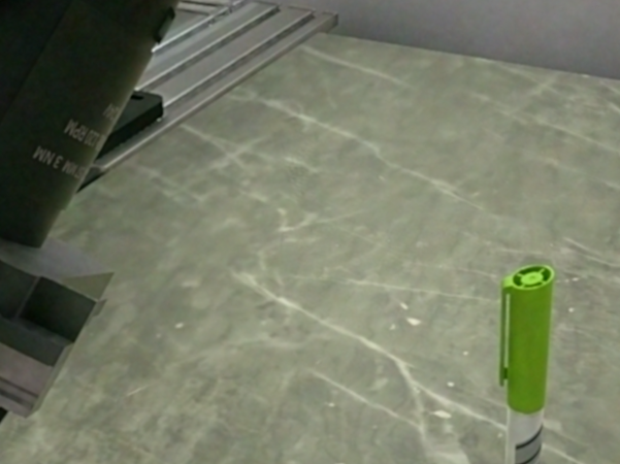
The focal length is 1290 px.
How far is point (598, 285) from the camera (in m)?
0.609
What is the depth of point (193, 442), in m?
0.495
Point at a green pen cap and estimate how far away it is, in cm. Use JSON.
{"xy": [528, 397], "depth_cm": 35.3}
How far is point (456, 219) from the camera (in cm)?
66.5
